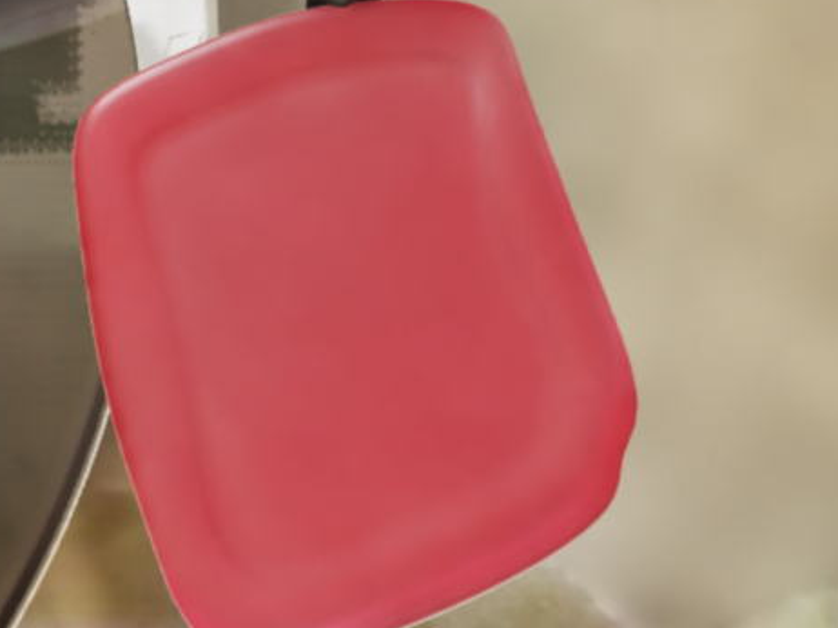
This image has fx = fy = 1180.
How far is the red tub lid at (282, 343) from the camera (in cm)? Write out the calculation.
True size ~ 17.2 cm
Endpoints: (109, 409), (581, 231)
Size in the image = sqrt((581 - 109)**2 + (409 - 231)**2) = 504 px
Distance = focal length * true size / size in the image = 1180 * 17.2 / 504 = 40.3 cm
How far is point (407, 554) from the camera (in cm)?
37.4
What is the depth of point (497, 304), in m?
0.402
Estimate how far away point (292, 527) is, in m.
0.379
